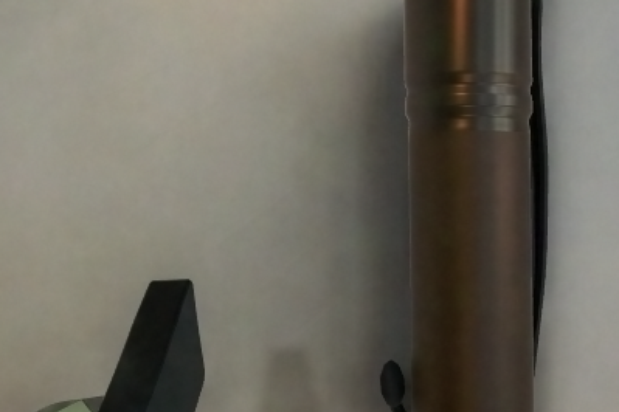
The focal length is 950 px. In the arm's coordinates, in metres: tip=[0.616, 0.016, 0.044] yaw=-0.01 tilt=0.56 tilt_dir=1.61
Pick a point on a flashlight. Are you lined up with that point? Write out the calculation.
Flashlight: pixel (463, 237)
Going straight down, the gripper lands at: (445, 278)
Gap right in the picture ≈ 0.003 m
Gap up in the picture ≈ 0.008 m
Picture right, in the arm's axes = (cos(yaw), sin(yaw)) = (cos(-0.01), sin(-0.01)) = (1.000, -0.010)
Picture up, in the arm's axes = (-sin(yaw), cos(yaw)) = (0.010, 1.000)
Move = gap right * picture right + gap up * picture up = 0.003 * (1.000, -0.010) + 0.008 * (0.010, 1.000) = (0.003, 0.008) m
New position = tip + move = (0.616, 0.016) + (0.003, 0.008) = (0.619, 0.024) m
Length of the move = sqrt(0.003^2 + 0.008^2) = 0.009 m
Lined up (within 0.02 m)? 0.009 < 0.02, so yes
